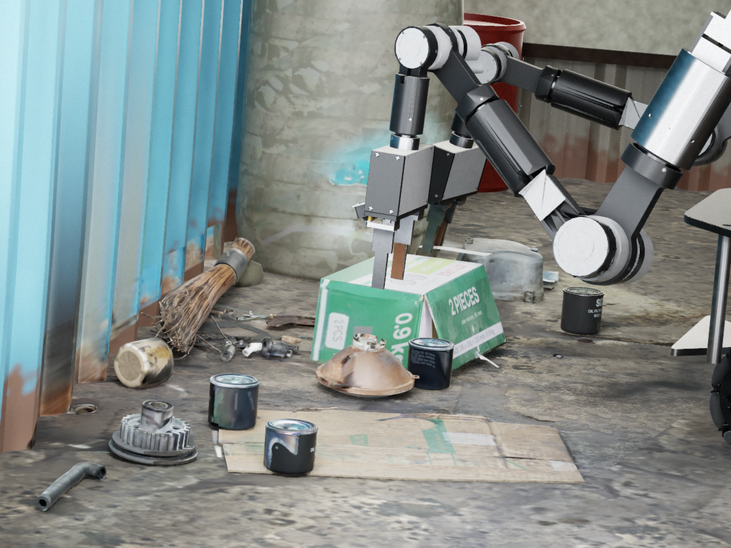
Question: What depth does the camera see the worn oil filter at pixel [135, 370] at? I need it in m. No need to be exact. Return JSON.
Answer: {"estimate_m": 4.0}

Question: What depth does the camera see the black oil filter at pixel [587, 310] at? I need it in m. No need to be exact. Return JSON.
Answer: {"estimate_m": 4.6}

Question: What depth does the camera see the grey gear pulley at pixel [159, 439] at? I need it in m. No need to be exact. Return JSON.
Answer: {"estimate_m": 3.6}

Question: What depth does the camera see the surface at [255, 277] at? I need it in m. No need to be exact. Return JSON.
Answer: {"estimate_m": 4.8}

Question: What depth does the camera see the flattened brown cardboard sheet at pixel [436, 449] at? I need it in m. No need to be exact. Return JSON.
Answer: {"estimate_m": 3.8}

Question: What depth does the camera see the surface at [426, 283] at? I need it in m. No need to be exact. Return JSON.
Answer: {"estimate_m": 4.2}

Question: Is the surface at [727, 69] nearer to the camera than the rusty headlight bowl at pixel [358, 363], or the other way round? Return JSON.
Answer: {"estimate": "surface at [727, 69]"}

